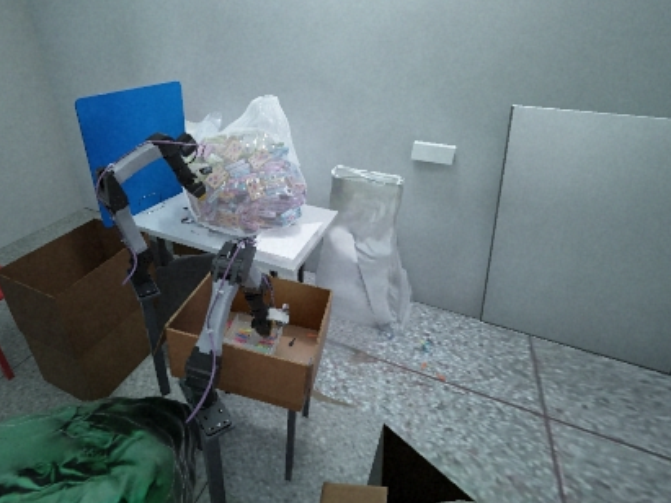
Prompt: Find the depth of the whitish-grey sack at (346, 260). Answer in feet. A rough figure will do. Just the number.
Response: 7

Prompt: Tell me if the spot at pixel (265, 391) is beyond 2 feet from the camera.
Response: Yes

Prompt: Estimate how far from the lens the spot at pixel (358, 172) is. Answer in feet. A rough figure will do. Just the number.
Response: 7

Prompt: How far from the camera would you say the spot at pixel (147, 485) is, in feet? A rough figure will do. Just the number.
Response: 3

Prompt: Do you think the spot at pixel (648, 333) or the spot at pixel (666, 208) is closer to the camera?
Response: spot at pixel (666, 208)

Prompt: From the camera's point of view, is the spot at pixel (438, 208) more than 6 feet away?
Response: Yes

Prompt: Give me the range from the camera to the spot at pixel (449, 355). Answer in feet. A rough figure will do. Just the number.
Response: 7

